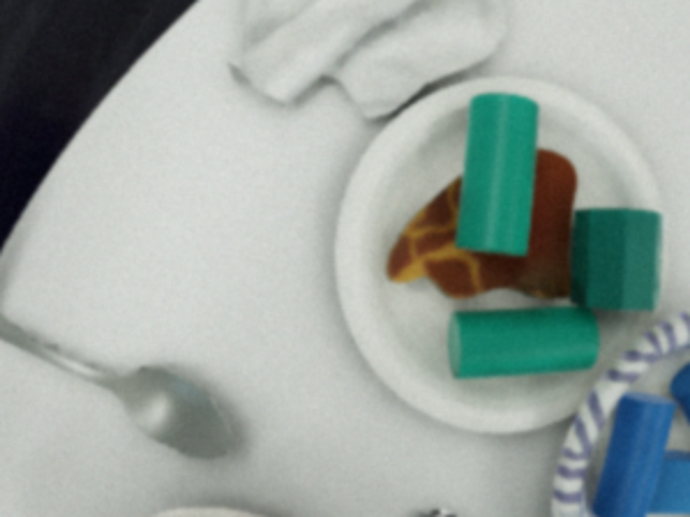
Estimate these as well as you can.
Not the pixel distance, the real one: how far is the point at (342, 504) from the green cylinder at (504, 160)? Use centimetres. Just the number.
16.9
Not the pixel distance, the real one: how far is the point at (462, 234) from the crumpled white cloth at (291, 19)? Use centimetres. Just the number.
12.3
Not the pixel distance, the real one: how far is the metal spoon at (160, 398) from the green octagonal block at (608, 261)? Use centimetres. Just the number.
20.2
Not the pixel distance, the real one: how far is the point at (285, 222) from the point at (257, 213)? Use centimetres. Just the number.
1.3
Not the pixel distance, the real one: how far is the point at (111, 430) from the point at (342, 361)? Use centimetres. Just the number.
11.8
What's the depth to the crumpled white cloth at (291, 19)? Use centimetres. Just the number.
22.4
Which is farther away in this picture, the green cylinder at (504, 160) or the point at (285, 222)?
point at (285, 222)
